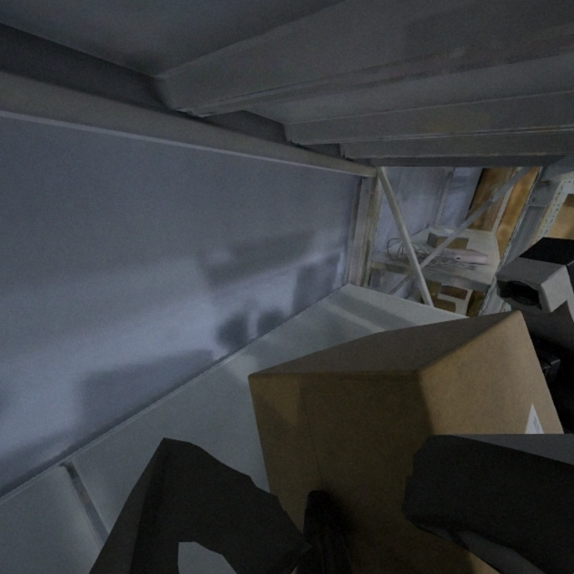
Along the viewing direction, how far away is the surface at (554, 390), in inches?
The camera is 6.2 inches from the surface at (554, 390).

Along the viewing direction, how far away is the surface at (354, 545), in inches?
The camera is 3.0 inches from the surface at (354, 545).

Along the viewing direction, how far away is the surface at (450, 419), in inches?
The camera is 2.2 inches from the surface at (450, 419).

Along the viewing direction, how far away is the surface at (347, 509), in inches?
The camera is 3.0 inches from the surface at (347, 509).

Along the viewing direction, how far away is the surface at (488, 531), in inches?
The camera is 0.4 inches from the surface at (488, 531).

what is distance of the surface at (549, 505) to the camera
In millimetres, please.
It's about 12 millimetres away.

